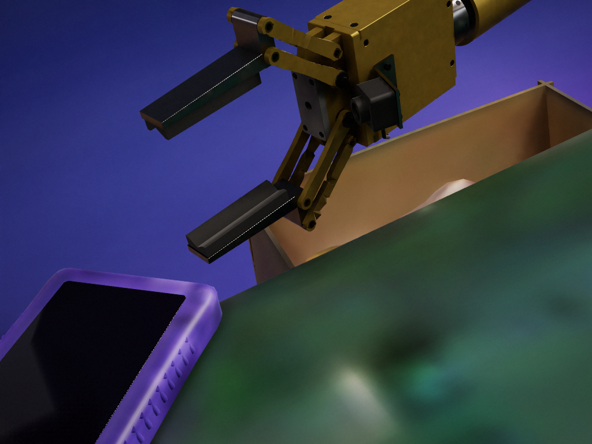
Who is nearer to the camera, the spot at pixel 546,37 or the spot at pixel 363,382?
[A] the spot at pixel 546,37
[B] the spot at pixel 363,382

[B]

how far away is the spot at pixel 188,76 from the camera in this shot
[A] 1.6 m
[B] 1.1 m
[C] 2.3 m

[C]

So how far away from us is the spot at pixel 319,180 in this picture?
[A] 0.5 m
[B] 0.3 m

[A]

